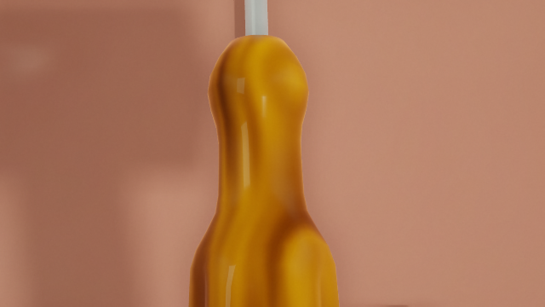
How far back from the lens is the orange handled screwdriver at x=269, y=240? Around 0.096 metres.
Can you tell how far the spot at x=218, y=202 is from the camera? Roughly 0.105 metres.
i need the depth for the spot at x=215, y=99 Close to 0.106 metres.
